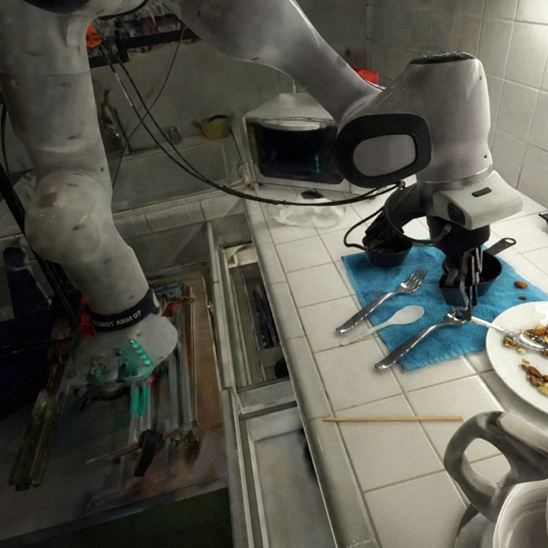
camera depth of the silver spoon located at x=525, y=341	0.585 m
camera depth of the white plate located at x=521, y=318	0.610 m
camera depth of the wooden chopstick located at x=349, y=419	0.539 m
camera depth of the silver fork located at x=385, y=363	0.597 m
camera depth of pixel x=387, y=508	0.450 m
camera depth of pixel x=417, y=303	0.691 m
